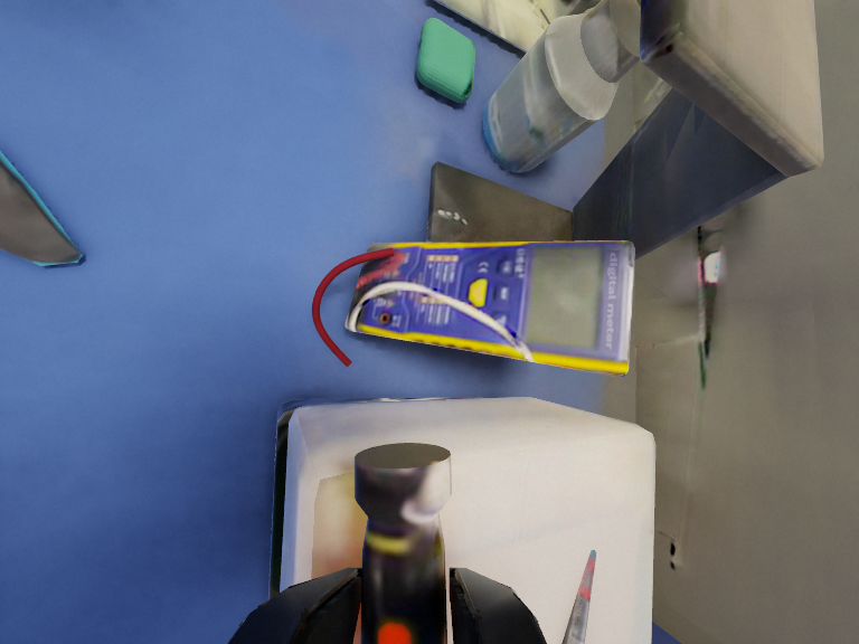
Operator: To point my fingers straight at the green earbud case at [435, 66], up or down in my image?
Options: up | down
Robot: up
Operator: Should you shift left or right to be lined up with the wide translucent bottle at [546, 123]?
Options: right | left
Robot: right
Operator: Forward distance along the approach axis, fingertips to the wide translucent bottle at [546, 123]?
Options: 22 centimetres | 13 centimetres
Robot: 13 centimetres
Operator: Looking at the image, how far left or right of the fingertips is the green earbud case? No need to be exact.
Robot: right by 1 centimetre
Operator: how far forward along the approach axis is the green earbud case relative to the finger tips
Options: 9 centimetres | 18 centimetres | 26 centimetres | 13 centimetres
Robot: 13 centimetres
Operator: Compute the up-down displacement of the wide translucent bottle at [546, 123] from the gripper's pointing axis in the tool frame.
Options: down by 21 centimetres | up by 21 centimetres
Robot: up by 21 centimetres
